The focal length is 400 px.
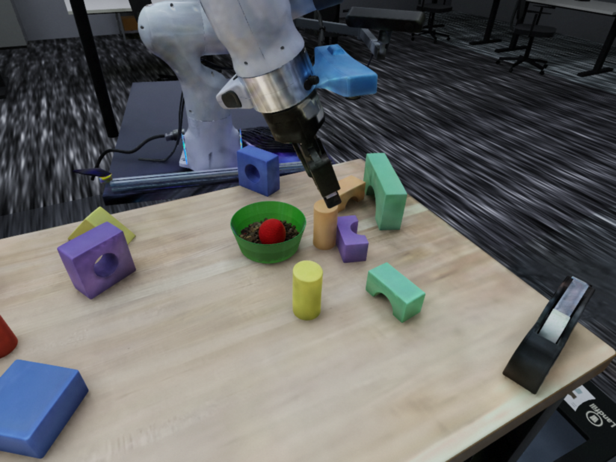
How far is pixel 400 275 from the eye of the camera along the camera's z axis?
1.824 ft

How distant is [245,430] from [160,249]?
339mm

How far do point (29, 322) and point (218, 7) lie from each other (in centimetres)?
45.6

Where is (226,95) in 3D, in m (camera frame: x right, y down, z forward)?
(-0.102, -0.170, 0.499)

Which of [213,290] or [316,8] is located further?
[213,290]

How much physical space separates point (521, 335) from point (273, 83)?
0.448m

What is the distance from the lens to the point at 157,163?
1099mm

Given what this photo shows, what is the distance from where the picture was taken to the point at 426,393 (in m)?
0.458

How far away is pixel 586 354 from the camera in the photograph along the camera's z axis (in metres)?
0.507

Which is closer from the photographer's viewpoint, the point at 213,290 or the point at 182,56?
the point at 213,290

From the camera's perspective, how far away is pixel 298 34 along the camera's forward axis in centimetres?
44.5

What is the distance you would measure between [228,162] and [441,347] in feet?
2.409

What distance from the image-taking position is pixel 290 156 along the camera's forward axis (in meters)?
1.166

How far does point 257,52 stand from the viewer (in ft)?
1.388

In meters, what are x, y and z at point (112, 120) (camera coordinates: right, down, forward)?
(-0.614, -0.348, 1.250)

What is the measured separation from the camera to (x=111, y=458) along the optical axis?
39.2cm

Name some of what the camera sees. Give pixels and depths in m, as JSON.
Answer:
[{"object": "purple block", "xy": [86, 248], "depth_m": 0.525}, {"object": "long green block", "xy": [375, 178], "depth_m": 0.723}, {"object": "light orange cylinder block", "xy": [329, 221], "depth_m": 0.620}, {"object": "black tape dispenser", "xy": [526, 369], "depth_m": 0.452}, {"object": "yellow cylinder block", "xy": [305, 301], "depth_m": 0.512}, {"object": "blue block", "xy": [40, 391], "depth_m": 0.405}]

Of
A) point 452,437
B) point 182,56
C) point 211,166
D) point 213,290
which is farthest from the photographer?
point 211,166
